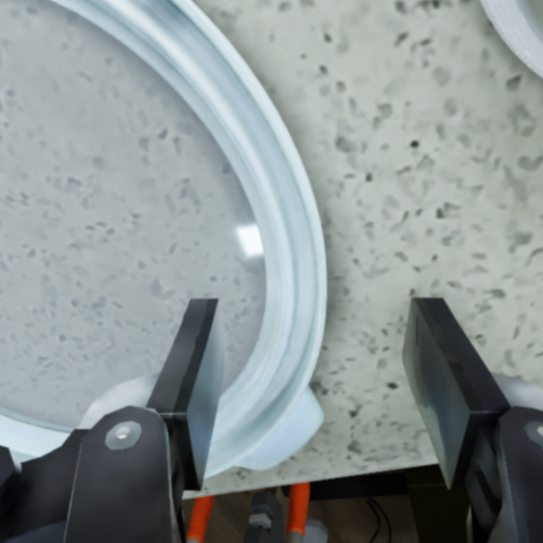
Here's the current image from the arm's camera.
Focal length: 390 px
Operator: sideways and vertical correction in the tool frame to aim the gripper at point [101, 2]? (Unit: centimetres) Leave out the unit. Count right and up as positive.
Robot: -4.6, 7.3
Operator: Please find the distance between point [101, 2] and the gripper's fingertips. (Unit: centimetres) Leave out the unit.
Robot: 8.7
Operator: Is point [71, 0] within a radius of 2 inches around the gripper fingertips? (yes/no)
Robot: no
